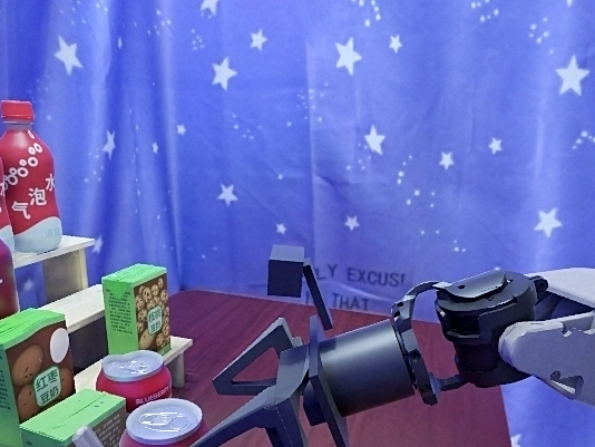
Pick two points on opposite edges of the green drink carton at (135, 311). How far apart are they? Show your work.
Actual size: about 7.3 cm
Edges: (104, 313), (169, 309)
Apparent size = sqrt((169 - 104)^2 + (313 - 309)^2) = 65 px
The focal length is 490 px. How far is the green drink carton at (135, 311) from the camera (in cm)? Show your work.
Depth = focal length * actual size / apparent size = 490 * 7.3 / 65 = 55.0 cm
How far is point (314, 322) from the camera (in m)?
0.38
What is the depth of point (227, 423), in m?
0.31
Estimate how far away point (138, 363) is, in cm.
44.5
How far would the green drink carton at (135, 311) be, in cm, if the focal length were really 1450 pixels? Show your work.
Depth = focal length * actual size / apparent size = 1450 * 7.3 / 65 = 162.8 cm
